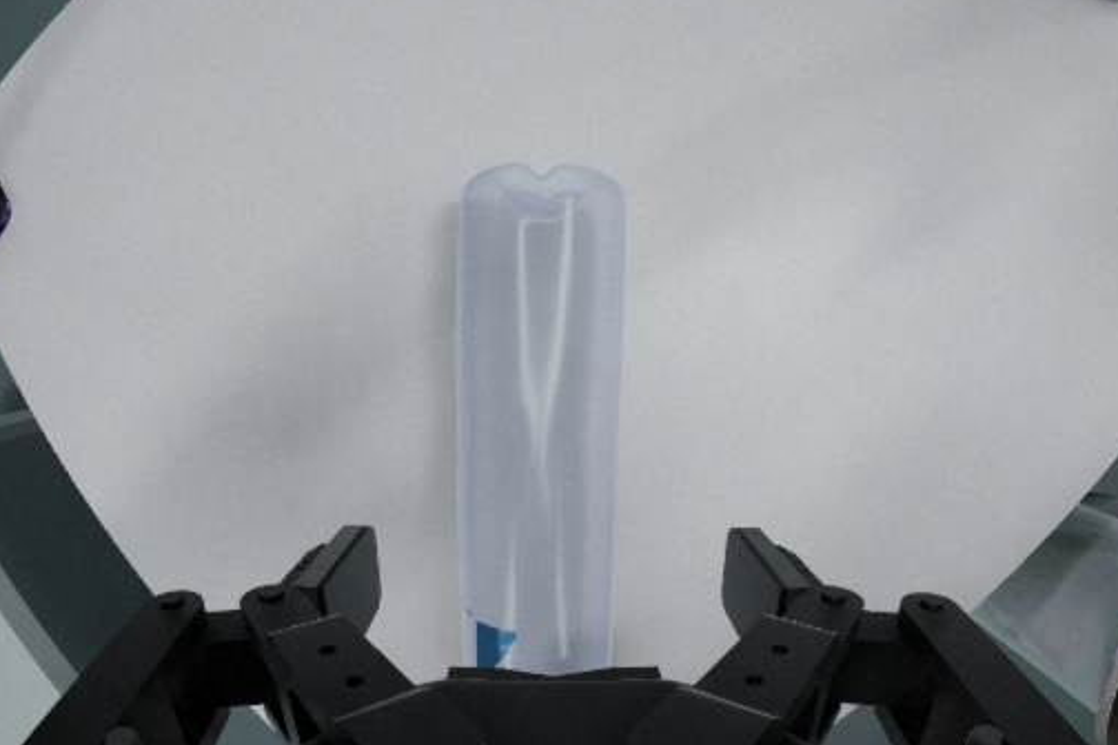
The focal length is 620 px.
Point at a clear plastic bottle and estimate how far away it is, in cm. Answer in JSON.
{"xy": [566, 284], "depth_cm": 19.8}
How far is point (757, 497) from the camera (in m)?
0.28
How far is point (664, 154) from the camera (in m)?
0.25
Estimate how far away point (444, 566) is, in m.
0.28
